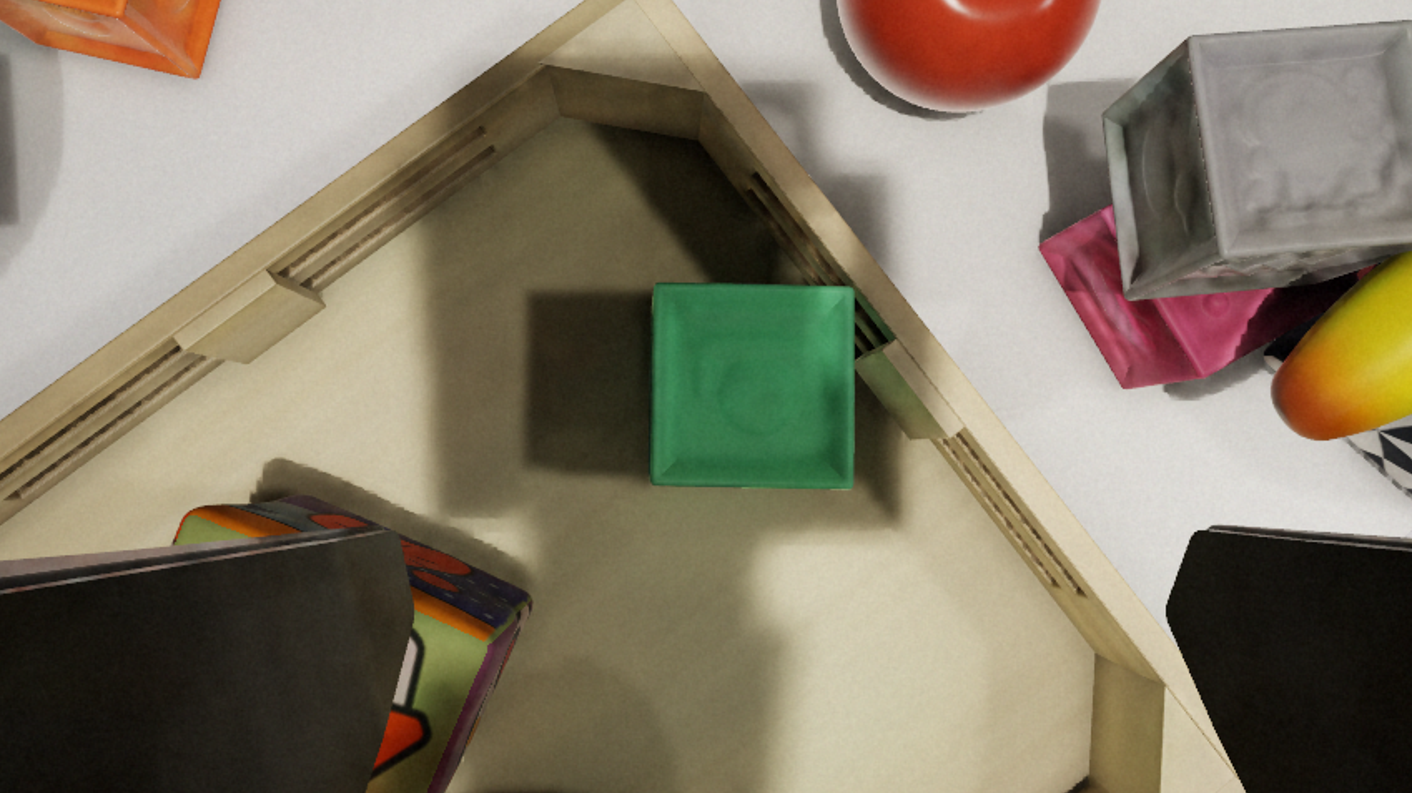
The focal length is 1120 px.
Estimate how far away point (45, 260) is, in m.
0.353
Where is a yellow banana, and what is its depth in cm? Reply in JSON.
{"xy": [1372, 338], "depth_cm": 26.4}
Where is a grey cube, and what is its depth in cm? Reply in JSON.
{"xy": [1316, 150], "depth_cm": 25.9}
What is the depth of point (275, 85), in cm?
36.0
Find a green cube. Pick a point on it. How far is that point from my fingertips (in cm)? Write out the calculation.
Where the fingertips would meet: pixel (792, 566), depth: about 10.6 cm
Green cube: pixel (752, 388), depth: about 30.1 cm
Forward = object depth - fingertip depth = 30.1 - 10.6 = 19.5 cm
Right of the fingertips: about 0.7 cm
Down from the fingertips: about -1.1 cm
Distance = sqrt(forward^2 + right^2 + down^2) = sqrt(19.5^2 + 0.7^2 + (-1.1)^2) = 19.5 cm
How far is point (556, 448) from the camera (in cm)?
34.7
